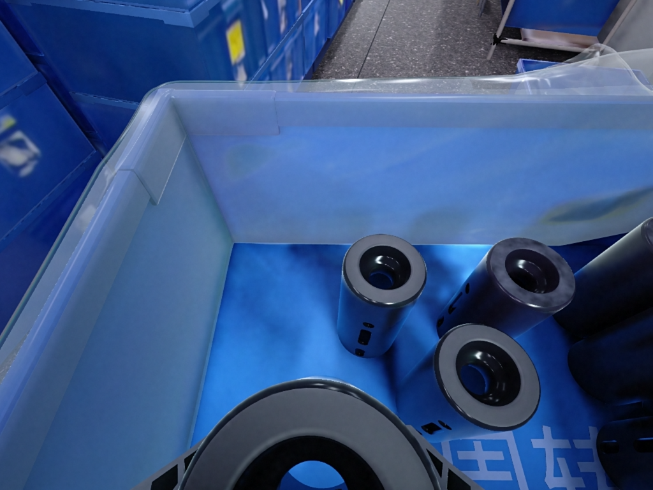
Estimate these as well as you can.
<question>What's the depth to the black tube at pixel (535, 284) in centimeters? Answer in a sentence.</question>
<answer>The black tube at pixel (535, 284) sits about 20.3 cm away.</answer>
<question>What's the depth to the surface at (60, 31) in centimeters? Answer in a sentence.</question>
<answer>The surface at (60, 31) sits about 84.2 cm away.</answer>
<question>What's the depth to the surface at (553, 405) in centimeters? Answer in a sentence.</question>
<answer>The surface at (553, 405) sits about 25.2 cm away.</answer>
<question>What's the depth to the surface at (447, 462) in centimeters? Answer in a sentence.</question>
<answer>The surface at (447, 462) sits about 7.5 cm away.</answer>
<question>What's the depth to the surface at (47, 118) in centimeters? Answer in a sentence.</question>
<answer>The surface at (47, 118) sits about 92.4 cm away.</answer>
